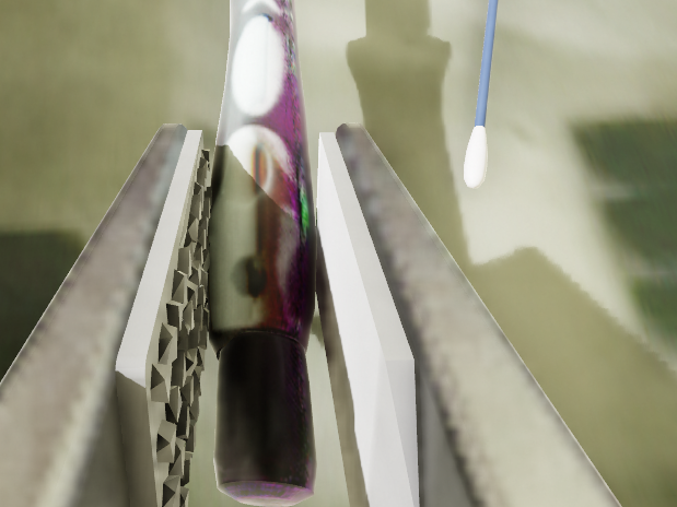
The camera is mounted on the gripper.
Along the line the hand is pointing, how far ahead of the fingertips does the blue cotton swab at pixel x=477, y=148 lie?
It's 0.040 m.
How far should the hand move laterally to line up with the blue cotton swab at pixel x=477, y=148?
It's 0.046 m to the right.
